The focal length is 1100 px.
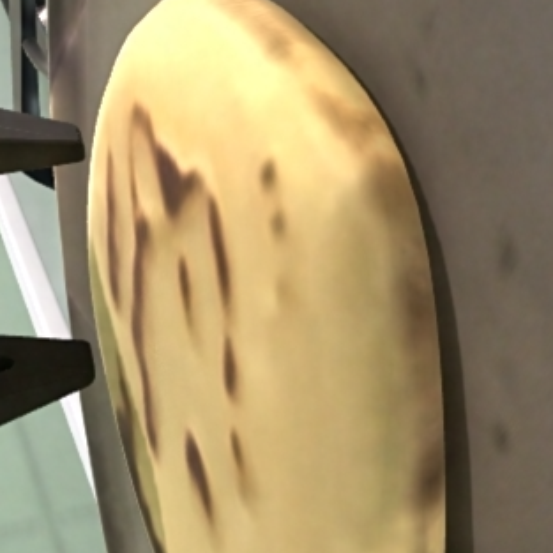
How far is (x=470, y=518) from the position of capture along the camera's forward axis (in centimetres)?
11.7

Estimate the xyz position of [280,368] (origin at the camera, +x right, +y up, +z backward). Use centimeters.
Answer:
(0.0, -1.0, -12.0)

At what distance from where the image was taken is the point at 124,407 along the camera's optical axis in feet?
0.618

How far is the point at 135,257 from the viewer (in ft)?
0.543

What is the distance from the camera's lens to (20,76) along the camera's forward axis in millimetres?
368

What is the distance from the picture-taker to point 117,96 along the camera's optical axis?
16.3cm

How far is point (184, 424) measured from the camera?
0.154m

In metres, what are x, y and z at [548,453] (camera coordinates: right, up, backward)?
(0.026, -0.017, -0.102)

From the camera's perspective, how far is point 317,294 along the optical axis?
0.114 m

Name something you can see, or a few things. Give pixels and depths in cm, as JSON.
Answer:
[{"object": "flatbread", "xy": [244, 493], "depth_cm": 13.5}]

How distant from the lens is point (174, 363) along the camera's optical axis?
0.154 meters

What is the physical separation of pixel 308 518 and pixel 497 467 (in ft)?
0.074

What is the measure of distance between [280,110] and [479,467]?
44 mm
